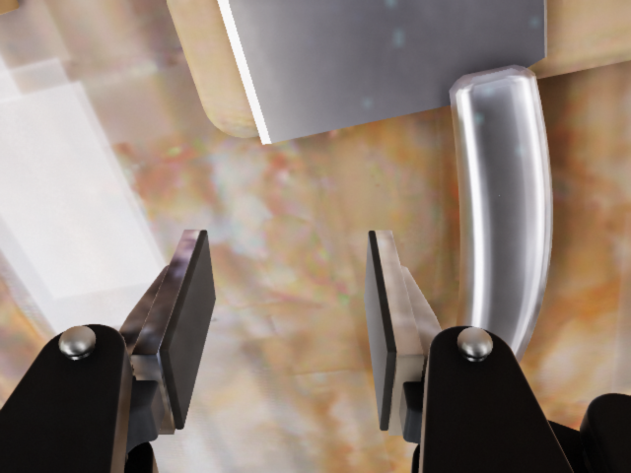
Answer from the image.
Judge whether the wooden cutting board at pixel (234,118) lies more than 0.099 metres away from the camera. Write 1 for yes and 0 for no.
1

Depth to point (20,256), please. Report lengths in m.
It's about 0.216 metres away.

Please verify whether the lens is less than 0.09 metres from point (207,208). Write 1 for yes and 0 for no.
0

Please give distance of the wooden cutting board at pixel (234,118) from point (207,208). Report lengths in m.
They're about 0.047 metres apart.

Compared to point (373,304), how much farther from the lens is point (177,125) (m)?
Point (177,125) is 0.077 metres farther back.

